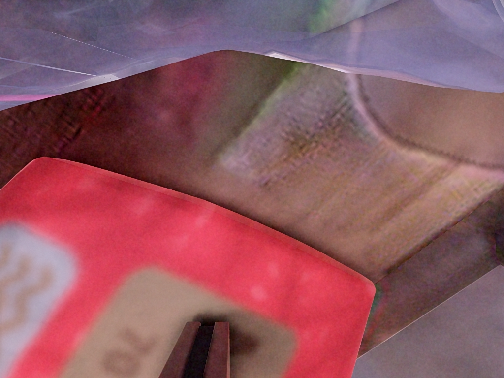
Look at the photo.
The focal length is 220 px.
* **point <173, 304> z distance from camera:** 0.073 m
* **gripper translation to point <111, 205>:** 0.035 m to the left, then 0.046 m up, then 0.013 m forward
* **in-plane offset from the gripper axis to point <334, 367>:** 0.046 m to the right, then 0.017 m down
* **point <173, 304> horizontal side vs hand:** left
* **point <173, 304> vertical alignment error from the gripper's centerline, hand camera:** 0.014 m up
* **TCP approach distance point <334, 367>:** 0.013 m
